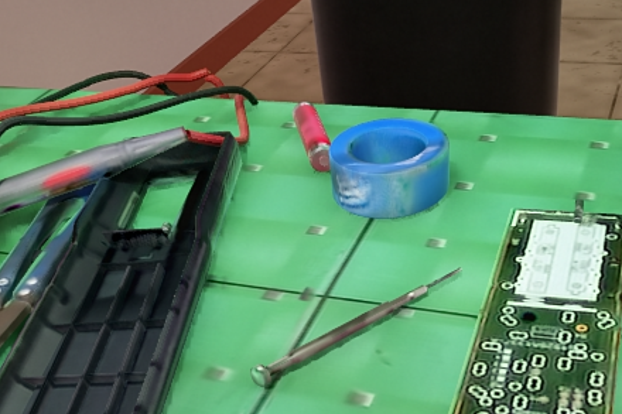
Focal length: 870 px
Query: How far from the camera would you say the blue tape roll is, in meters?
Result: 0.305 metres
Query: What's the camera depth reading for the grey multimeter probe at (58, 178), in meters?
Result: 0.296 metres
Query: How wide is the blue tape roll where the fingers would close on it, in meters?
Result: 0.039 metres
